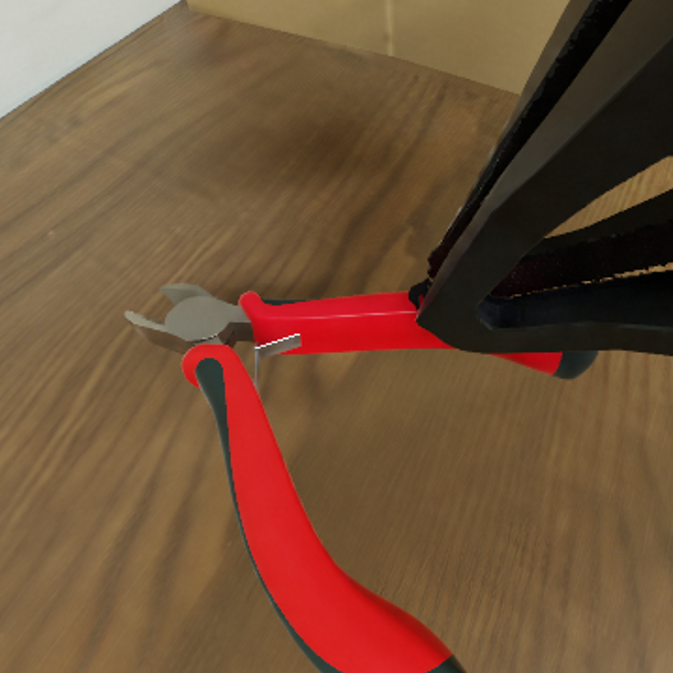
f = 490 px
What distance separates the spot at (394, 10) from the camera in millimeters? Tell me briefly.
367 mm, roughly.
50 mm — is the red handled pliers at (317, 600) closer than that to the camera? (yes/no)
No
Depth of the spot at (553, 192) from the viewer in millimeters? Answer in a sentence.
The spot at (553, 192) sits about 66 mm away.
